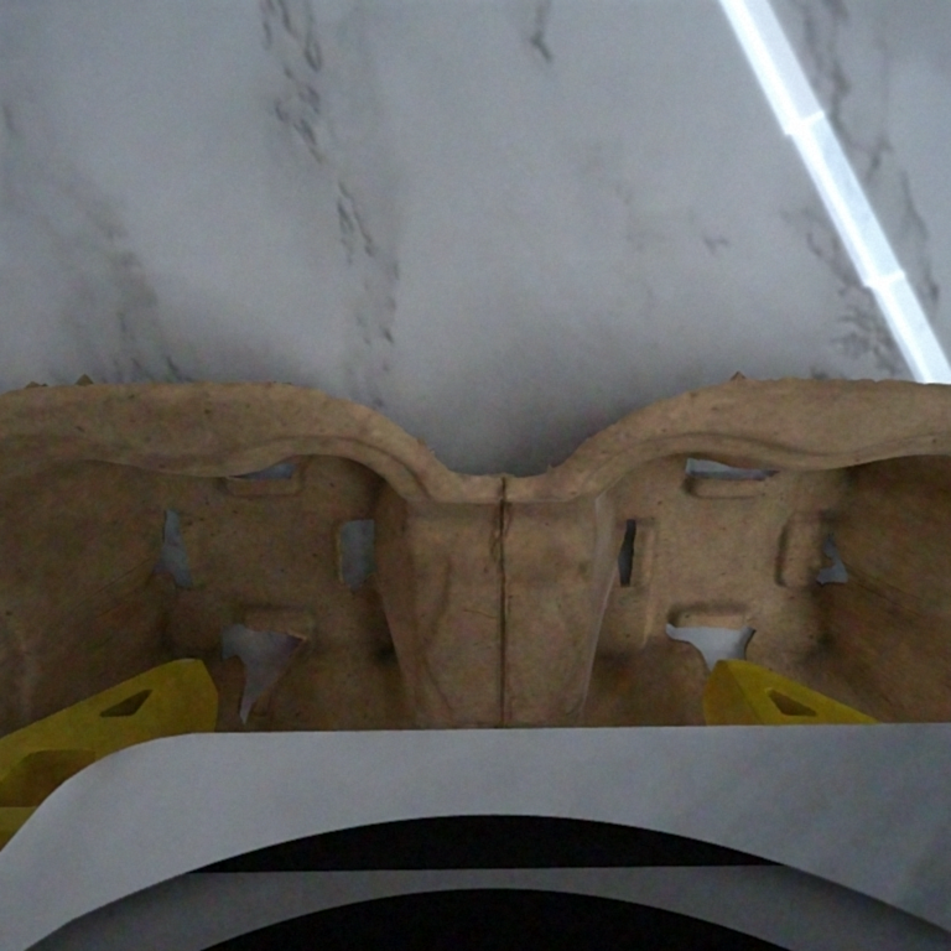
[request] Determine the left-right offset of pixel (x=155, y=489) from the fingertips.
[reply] 2.9 in left.
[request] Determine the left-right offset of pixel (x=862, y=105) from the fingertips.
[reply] 3.0 in right.
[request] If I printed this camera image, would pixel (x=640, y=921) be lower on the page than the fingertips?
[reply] Yes.
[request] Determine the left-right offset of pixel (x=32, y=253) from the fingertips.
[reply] 3.6 in left.
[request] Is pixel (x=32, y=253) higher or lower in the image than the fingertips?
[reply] Higher.
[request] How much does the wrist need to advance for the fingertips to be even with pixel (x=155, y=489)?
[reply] 1.9 in.
